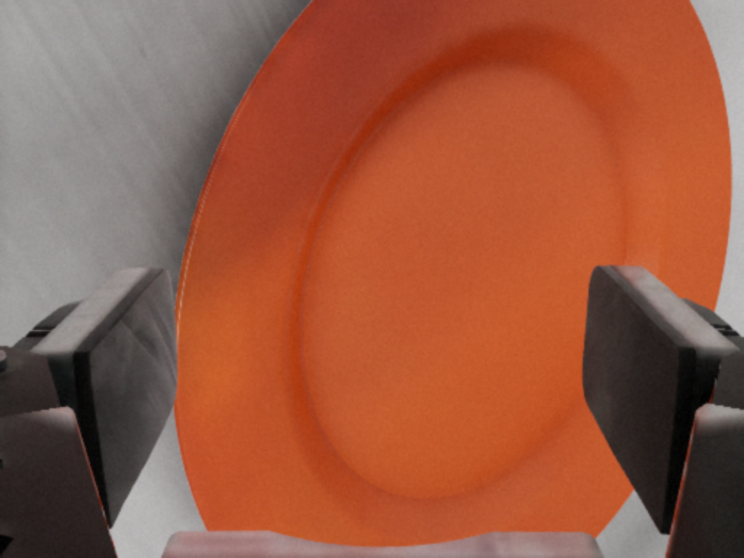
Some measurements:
**Question:** Tell me the along-axis distance from the gripper's tips to pixel (625,3). Answer in inches.
**Answer:** 7.2 inches.

**Question:** I need the distance from the fingertips to pixel (12,192). Answer in inches.
**Answer:** 4.6 inches.

**Question:** Is it an upward or downward move in the gripper's image to point at pixel (625,3)?
**Answer:** Up.

